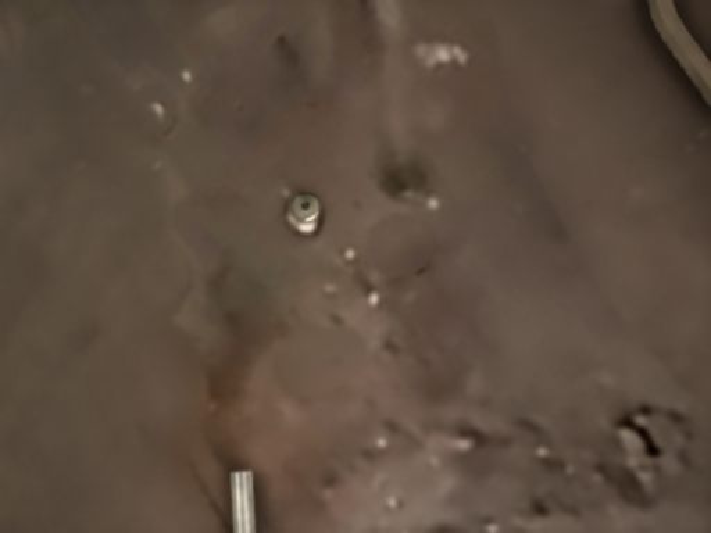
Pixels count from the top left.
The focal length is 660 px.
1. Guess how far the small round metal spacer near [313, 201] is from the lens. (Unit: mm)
305 mm
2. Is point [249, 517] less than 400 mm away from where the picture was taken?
yep
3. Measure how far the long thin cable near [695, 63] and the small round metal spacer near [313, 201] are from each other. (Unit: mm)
185 mm
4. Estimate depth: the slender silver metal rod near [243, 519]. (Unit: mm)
274 mm
